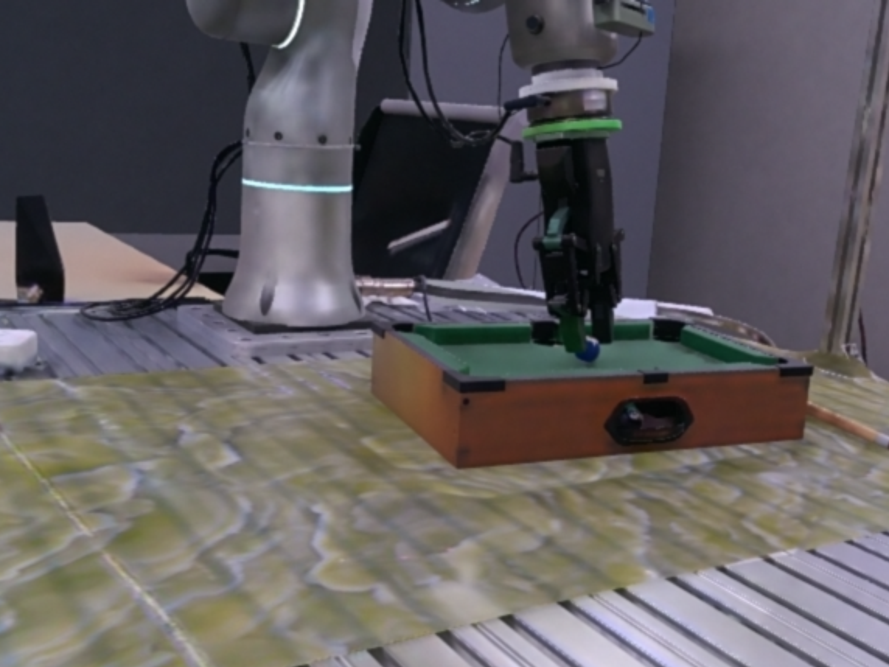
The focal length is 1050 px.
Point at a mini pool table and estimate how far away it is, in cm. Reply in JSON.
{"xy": [451, 392], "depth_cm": 82.9}
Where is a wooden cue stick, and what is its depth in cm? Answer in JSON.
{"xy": [835, 420], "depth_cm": 103.5}
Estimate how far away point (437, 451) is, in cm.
86.1
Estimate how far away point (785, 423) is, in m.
0.98
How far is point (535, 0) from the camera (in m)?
0.90
